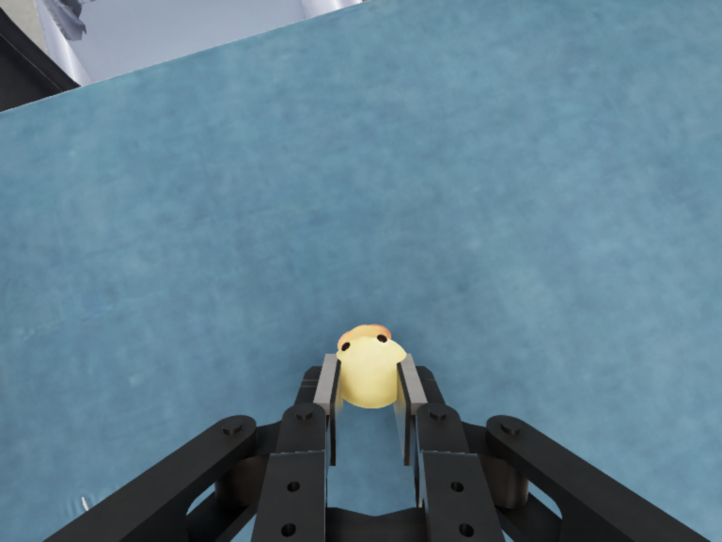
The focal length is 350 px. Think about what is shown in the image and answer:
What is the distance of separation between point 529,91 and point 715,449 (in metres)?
0.219

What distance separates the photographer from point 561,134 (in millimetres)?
203

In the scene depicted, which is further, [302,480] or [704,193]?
[704,193]

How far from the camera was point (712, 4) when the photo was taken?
0.694 feet

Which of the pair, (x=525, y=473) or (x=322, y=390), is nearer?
(x=525, y=473)

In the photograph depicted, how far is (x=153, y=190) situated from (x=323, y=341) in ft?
0.426

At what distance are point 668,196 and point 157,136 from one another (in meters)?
0.296

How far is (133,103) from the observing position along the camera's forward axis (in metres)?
0.205

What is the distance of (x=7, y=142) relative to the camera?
0.664 ft

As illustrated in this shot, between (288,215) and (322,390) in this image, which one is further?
(288,215)

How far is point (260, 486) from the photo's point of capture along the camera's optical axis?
0.300 feet

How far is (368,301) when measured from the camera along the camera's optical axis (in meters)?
0.192

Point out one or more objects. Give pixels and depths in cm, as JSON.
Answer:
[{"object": "yellow rubber duck", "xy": [369, 374], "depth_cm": 12.7}]

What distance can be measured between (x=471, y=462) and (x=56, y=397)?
0.220 metres

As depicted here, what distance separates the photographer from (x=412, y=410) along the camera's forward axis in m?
0.106

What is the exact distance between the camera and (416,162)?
7.91 inches

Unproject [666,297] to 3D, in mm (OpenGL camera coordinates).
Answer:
(168, -15, -192)

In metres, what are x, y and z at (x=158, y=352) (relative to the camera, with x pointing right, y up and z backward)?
(-0.110, -0.044, -0.189)
